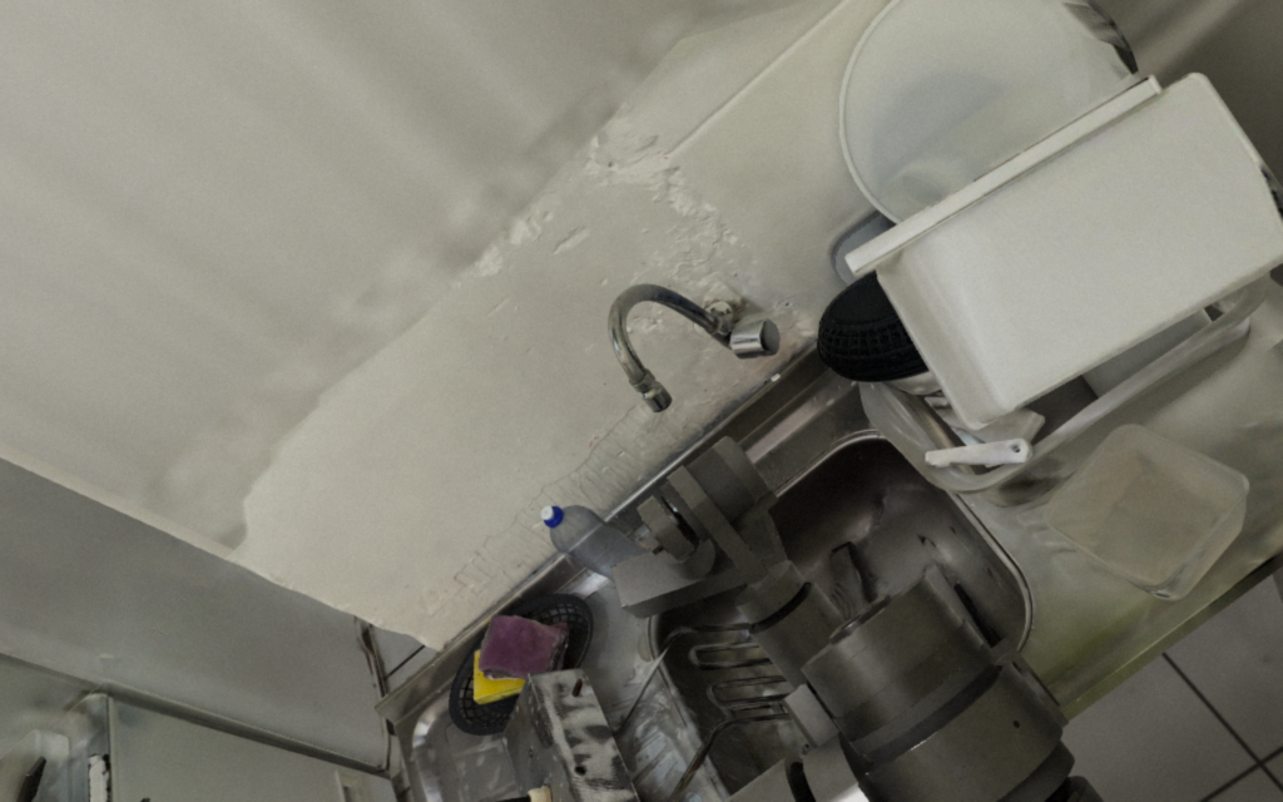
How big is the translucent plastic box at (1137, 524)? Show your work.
True size ≈ 13.8 cm
Opposite edges: (1102, 568), (1197, 451)
Apparent size = √((1197 - 1102)² + (568 - 451)²) = 151 px
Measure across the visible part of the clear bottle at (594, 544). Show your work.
True size ≈ 5.8 cm
Opposite edges: (581, 564), (610, 524)
Apparent size = √((610 - 581)² + (564 - 524)²) = 49 px
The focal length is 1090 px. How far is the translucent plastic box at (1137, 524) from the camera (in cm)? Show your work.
Depth = focal length · true size / apparent size = 1090 · 13.8 / 151 = 99.6 cm
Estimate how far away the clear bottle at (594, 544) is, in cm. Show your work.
Depth = focal length · true size / apparent size = 1090 · 5.8 / 49 = 129.0 cm
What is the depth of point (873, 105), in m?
1.12
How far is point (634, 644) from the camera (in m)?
1.37
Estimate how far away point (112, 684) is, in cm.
204.7
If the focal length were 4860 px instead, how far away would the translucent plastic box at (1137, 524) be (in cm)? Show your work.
Depth = focal length · true size / apparent size = 4860 · 13.8 / 151 = 444.2 cm
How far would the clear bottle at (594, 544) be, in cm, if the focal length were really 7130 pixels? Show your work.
Depth = focal length · true size / apparent size = 7130 · 5.8 / 49 = 844.0 cm
